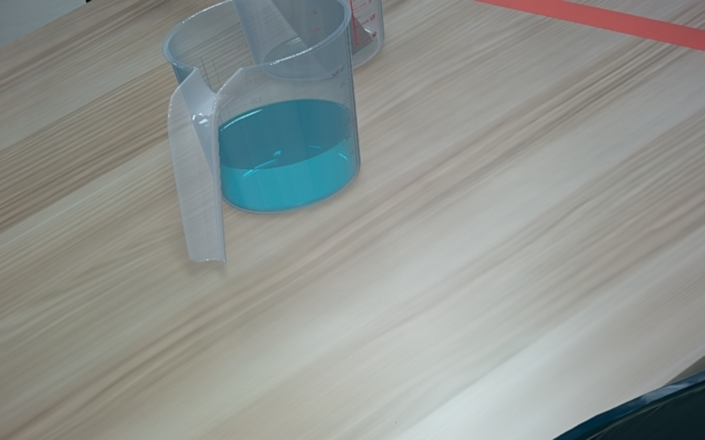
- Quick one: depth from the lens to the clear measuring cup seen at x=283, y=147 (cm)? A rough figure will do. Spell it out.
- one hundred thirty-three centimetres
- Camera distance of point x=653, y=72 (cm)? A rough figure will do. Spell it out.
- one hundred forty-three centimetres
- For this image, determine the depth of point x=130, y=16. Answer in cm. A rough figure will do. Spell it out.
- one hundred sixty-three centimetres
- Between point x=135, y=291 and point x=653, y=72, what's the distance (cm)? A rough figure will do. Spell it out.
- thirty centimetres
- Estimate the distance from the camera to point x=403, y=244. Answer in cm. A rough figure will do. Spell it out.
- one hundred thirty-one centimetres
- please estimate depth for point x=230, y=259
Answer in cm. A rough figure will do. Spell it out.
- one hundred thirty-three centimetres
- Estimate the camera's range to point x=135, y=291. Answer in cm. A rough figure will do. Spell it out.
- one hundred thirty-two centimetres
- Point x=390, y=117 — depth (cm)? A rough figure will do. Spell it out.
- one hundred forty-four centimetres
